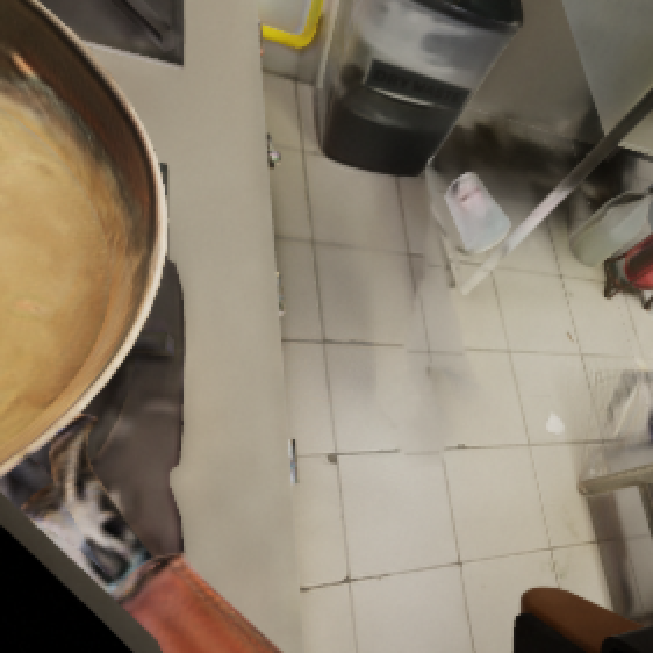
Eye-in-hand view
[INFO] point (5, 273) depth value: 25 centimetres
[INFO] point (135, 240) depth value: 25 centimetres
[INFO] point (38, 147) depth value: 29 centimetres
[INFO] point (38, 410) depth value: 22 centimetres
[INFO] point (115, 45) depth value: 41 centimetres
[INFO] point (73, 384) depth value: 22 centimetres
